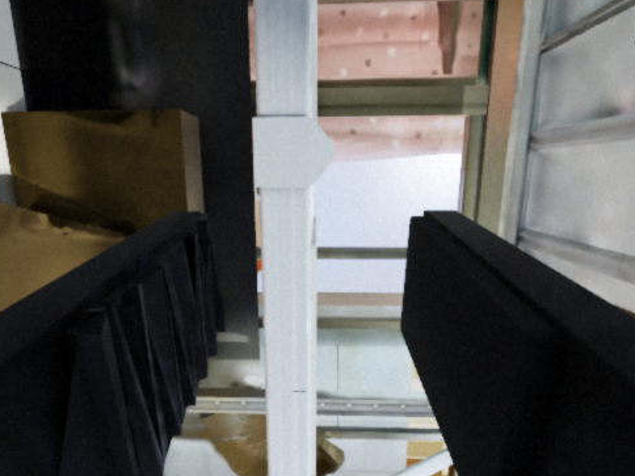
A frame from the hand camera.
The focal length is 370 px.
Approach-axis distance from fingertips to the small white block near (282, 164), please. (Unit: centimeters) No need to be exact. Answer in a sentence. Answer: Depth-wise, along the approach, the small white block near (282, 164) lies in front of the fingers by 26 cm.
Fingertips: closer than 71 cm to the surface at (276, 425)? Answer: yes
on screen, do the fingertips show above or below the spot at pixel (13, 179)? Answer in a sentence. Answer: In the image, the fingertips are below the spot at pixel (13, 179).
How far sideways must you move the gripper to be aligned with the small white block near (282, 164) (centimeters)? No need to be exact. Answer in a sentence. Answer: Seen from the wrist camera, the small white block near (282, 164) is offset from the fingertips by 3 cm left.
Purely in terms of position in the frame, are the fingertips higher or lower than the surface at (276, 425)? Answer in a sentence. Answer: The fingertips are higher in the frame.
